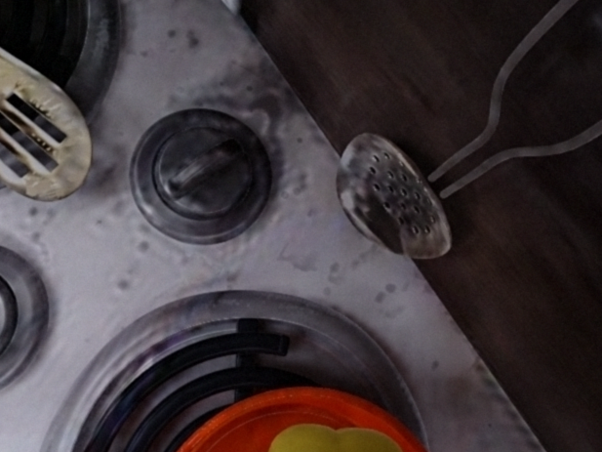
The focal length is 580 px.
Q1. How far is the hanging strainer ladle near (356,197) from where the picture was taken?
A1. 8.1 in.

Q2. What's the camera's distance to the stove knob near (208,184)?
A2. 8.4 in.

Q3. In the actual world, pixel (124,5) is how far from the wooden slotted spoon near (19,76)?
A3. 2.3 in.

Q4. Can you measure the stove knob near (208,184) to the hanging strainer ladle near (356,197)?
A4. 2.1 in.

